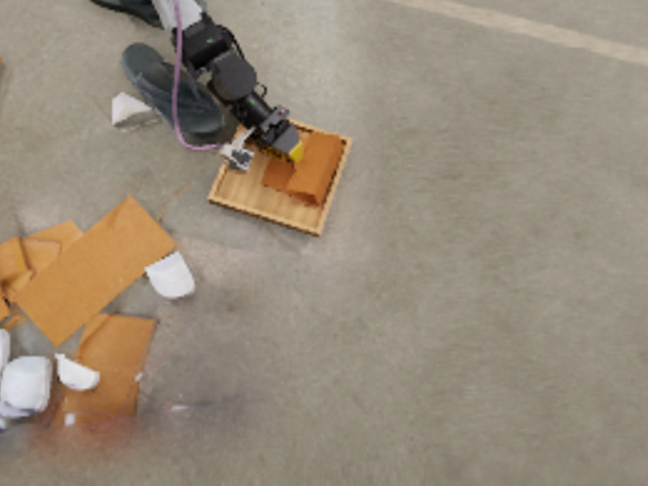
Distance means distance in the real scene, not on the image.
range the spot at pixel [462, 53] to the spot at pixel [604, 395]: 722 mm
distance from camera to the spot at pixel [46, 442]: 883 mm
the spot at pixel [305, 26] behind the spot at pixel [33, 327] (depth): 176 mm
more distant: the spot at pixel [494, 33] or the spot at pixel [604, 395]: the spot at pixel [494, 33]
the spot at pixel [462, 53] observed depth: 1102 mm
